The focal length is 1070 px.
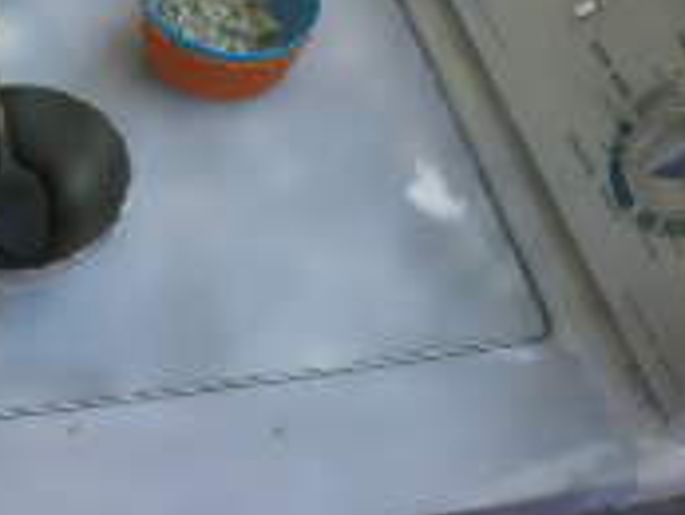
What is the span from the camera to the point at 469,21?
757 millimetres

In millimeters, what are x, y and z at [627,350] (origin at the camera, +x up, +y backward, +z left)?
(-50, -647, -161)

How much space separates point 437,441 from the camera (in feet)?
1.955

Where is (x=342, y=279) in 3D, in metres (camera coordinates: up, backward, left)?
(-0.011, -0.635, 0.002)

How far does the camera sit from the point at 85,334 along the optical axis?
577 millimetres

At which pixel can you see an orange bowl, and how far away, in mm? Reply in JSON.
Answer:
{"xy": [203, 77], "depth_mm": 653}

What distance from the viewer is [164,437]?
22.06 inches

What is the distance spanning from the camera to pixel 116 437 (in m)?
0.554

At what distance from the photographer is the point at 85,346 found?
57.4 centimetres

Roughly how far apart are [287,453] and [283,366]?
0.050 m

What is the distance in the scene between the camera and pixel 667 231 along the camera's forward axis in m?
0.617

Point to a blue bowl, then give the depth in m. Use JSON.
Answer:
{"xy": [302, 9], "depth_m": 0.700}

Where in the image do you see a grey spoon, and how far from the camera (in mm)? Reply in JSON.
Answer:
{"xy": [17, 207], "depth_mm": 595}

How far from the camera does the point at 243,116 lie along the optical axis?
682mm

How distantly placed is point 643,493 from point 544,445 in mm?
67
